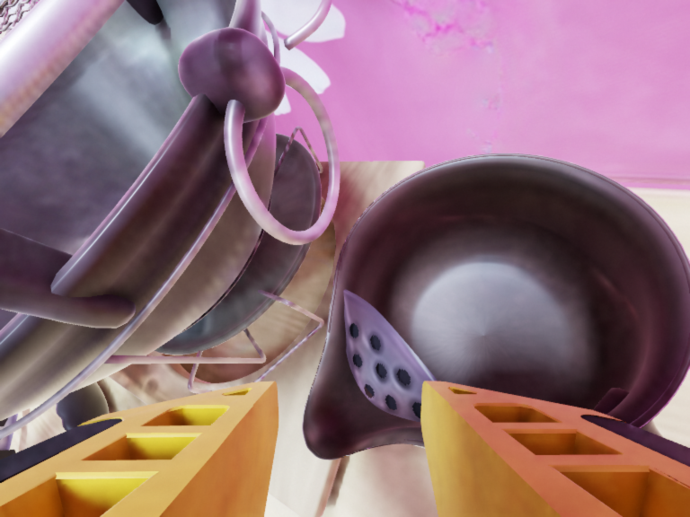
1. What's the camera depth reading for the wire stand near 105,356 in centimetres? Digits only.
7.8
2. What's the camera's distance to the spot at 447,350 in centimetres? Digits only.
16.2
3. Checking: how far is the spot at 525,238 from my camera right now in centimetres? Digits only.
15.3
